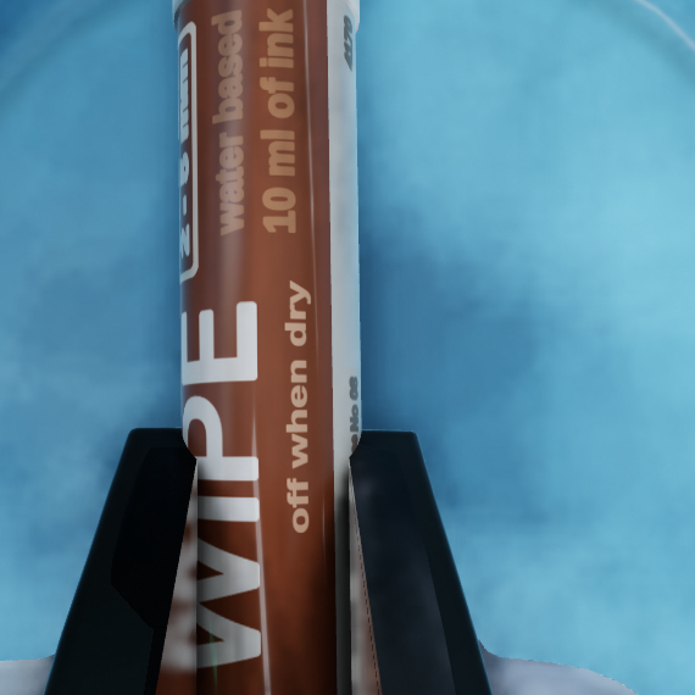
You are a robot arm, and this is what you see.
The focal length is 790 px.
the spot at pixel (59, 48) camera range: 0.096m.
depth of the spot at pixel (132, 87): 0.096m.
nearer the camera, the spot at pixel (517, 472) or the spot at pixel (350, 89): The spot at pixel (350, 89).
